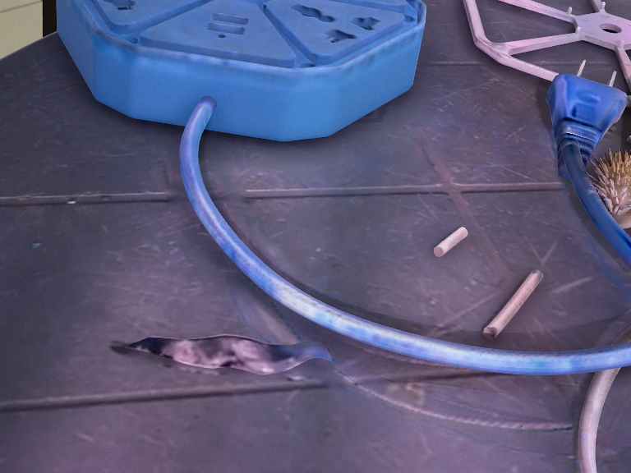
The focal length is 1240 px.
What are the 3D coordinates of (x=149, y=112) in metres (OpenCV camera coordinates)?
(-0.062, -0.047, 0.462)

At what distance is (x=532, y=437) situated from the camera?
13.61 inches

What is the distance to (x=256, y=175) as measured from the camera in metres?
0.445

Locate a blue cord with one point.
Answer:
(580,110)

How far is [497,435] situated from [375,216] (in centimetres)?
11.1

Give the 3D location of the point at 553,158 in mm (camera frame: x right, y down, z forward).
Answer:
(92, -30, 480)

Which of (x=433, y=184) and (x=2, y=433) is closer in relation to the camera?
(x=2, y=433)

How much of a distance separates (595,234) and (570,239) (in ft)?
0.036

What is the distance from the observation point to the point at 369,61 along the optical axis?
470mm

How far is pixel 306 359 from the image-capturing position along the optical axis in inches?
14.06

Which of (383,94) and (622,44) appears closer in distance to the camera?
(383,94)

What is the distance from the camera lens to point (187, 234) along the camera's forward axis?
0.409m

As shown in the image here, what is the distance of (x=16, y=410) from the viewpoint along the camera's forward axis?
33.1 cm

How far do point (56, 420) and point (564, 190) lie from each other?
0.219 meters

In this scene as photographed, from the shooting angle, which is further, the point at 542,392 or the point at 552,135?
the point at 552,135

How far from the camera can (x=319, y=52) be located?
461mm

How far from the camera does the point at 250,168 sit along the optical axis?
44.8 cm

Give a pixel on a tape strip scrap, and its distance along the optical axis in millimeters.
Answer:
[180,349], 357 millimeters

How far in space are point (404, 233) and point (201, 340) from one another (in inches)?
3.74
